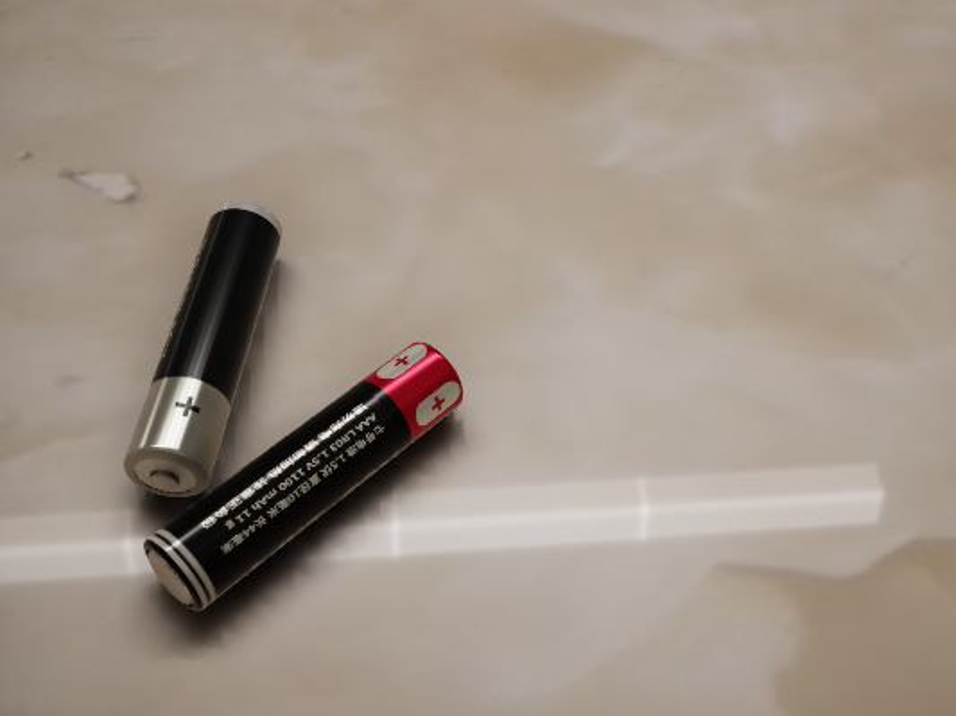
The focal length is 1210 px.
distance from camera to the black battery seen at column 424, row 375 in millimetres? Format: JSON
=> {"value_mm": 150}
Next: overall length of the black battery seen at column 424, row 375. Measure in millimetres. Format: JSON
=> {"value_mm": 42}
